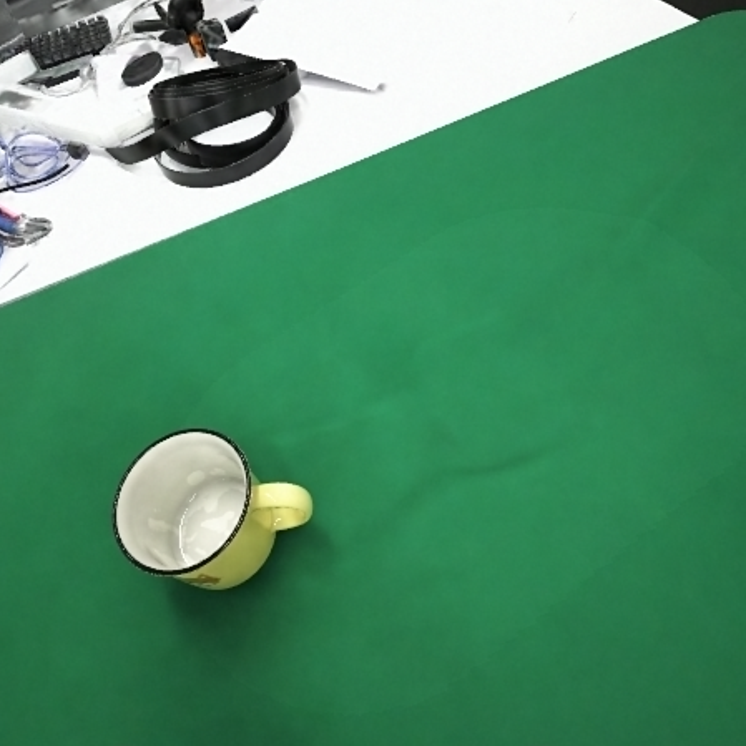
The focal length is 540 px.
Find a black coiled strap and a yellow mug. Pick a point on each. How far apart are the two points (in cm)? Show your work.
Black coiled strap: at (196, 115), depth: about 66.8 cm
Yellow mug: at (195, 497), depth: about 42.9 cm
Offset in the image plane: about 40.4 cm
Depth offset = 66.8 - 42.9 = 23.9 cm
Total distance = sqrt(offset in the image plane^2 + depth offset^2) = sqrt(40.4^2 + 23.9^2) = 46.9 cm
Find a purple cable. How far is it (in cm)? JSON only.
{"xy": [2, 171], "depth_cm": 84.4}
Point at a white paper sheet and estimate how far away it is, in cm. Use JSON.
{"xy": [333, 47], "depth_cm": 81.3}
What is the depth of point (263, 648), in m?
0.365
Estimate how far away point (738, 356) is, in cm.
40.7
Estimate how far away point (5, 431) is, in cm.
52.3
